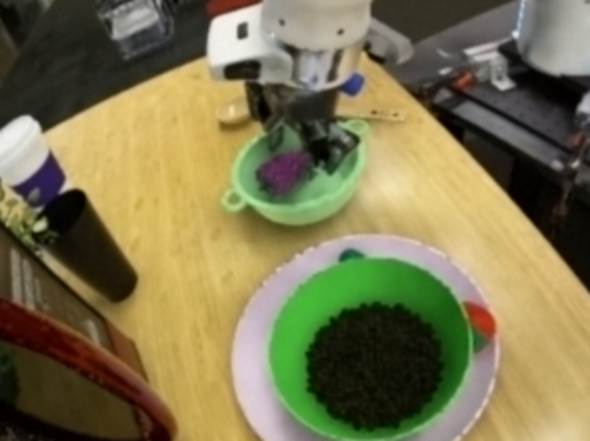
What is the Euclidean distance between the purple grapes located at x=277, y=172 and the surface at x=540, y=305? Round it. 33 centimetres.
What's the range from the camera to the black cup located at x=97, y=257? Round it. 44 centimetres.
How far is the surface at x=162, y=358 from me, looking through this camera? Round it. 44 centimetres.
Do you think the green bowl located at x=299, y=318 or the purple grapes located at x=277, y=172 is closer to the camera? The green bowl.
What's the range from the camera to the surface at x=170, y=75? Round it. 87 centimetres.
